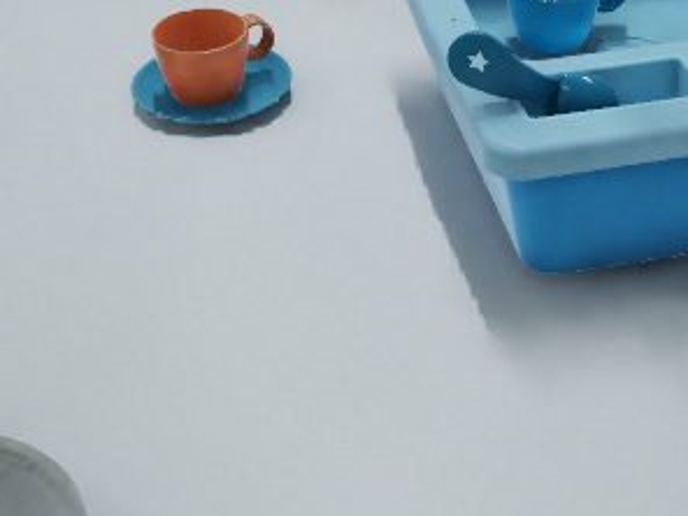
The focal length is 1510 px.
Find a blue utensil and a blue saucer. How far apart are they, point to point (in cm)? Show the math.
Blue utensil: at (510, 84), depth ≈ 73.8 cm
Blue saucer: at (159, 101), depth ≈ 93.1 cm
Offset across the image ≈ 21.3 cm
Depth offset = 93.1 - 73.8 = 19.3 cm
Straight-line distance = √(offset across the image² + depth offset²) = √(21.3² + 19.3²) = 28.7 cm
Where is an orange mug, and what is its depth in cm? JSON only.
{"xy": [184, 38], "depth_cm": 94.3}
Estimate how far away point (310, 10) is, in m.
1.04
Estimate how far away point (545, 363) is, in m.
0.74
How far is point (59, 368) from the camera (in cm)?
73.1
